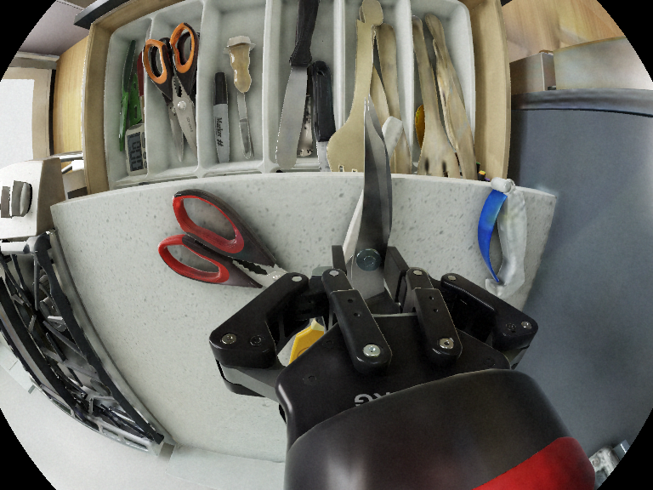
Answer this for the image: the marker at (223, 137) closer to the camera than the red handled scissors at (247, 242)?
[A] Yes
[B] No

B

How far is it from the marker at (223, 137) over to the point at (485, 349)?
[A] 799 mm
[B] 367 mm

B

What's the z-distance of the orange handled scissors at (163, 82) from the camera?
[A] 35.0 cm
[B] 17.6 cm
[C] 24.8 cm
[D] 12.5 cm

C

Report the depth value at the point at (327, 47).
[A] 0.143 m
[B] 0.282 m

B

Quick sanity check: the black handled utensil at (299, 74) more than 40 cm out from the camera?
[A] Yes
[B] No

B

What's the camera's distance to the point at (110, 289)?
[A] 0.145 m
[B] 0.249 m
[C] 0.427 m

B

